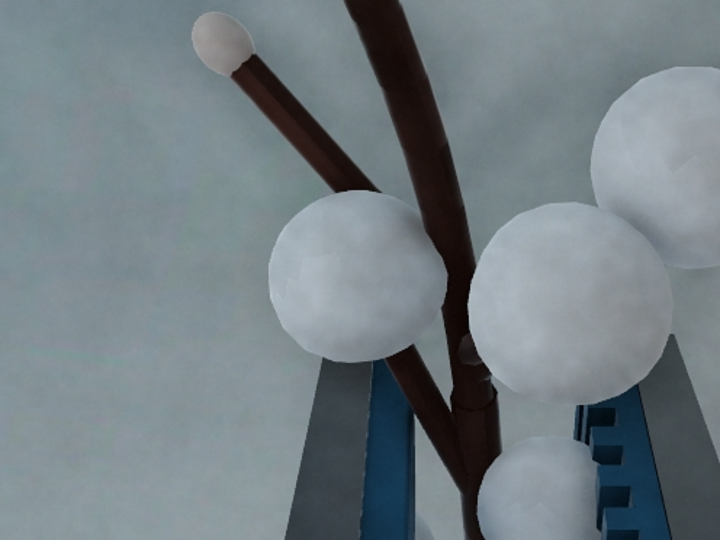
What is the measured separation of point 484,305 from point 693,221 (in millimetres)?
11

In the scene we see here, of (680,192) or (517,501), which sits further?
(517,501)

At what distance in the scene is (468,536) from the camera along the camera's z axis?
95 millimetres

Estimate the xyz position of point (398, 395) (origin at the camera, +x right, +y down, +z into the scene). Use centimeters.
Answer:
(0.3, 0.9, 8.9)

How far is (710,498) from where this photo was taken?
78 millimetres

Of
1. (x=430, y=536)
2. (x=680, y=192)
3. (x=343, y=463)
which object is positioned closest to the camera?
(x=680, y=192)

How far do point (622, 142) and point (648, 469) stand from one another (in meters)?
0.03

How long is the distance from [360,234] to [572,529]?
0.083 feet

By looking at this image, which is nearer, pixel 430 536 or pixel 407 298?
pixel 407 298

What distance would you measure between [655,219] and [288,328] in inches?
0.99

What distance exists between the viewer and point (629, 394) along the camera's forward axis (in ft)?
0.29

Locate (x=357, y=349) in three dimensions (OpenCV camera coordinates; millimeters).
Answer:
(0, 5, 75)

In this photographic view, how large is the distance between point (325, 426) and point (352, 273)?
0.055 feet

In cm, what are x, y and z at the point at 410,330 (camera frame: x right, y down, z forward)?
(0.3, 0.4, 7.5)

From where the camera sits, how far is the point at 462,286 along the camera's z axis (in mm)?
78

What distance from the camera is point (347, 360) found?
0.08m

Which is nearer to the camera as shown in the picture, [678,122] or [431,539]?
[678,122]

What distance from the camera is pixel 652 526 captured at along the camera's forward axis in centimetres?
7.6

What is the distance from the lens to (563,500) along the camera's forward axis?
0.08 meters

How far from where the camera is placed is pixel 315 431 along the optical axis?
8.5 cm

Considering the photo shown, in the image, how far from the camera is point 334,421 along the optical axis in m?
0.09

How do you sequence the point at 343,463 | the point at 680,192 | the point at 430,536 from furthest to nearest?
the point at 430,536, the point at 343,463, the point at 680,192
